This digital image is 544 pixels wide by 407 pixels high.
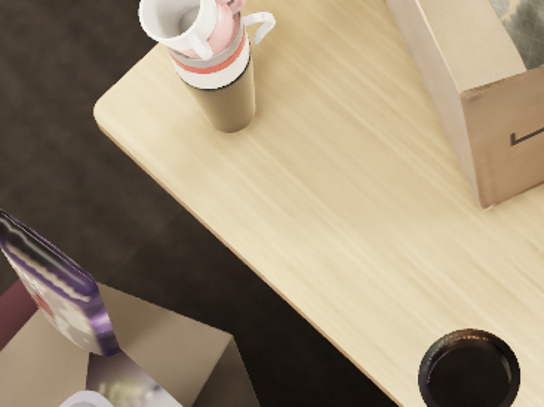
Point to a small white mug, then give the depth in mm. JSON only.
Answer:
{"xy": [163, 18], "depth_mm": 2308}

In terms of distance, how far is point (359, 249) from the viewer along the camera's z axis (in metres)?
2.434

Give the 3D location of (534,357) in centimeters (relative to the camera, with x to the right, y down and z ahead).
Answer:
(23.9, 14.1, 237.6)

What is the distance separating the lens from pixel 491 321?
239.3cm

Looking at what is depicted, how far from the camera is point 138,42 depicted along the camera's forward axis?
3446mm

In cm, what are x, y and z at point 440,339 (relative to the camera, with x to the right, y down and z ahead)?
(15.5, 12.5, 239.0)

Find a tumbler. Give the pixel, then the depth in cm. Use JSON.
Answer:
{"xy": [220, 104], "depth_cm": 240.4}

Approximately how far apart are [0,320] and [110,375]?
14.4cm

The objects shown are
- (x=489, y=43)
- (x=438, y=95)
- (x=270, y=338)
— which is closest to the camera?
(x=489, y=43)

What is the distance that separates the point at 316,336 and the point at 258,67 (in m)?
0.812

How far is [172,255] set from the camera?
10.924 feet

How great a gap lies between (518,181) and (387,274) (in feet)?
0.488

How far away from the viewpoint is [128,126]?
250.8 cm

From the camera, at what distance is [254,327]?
3281 millimetres

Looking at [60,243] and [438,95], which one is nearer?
[438,95]

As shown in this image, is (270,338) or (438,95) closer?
(438,95)

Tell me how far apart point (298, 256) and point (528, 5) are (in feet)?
1.273

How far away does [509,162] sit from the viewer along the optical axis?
7.723ft

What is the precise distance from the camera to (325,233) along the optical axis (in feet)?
8.018
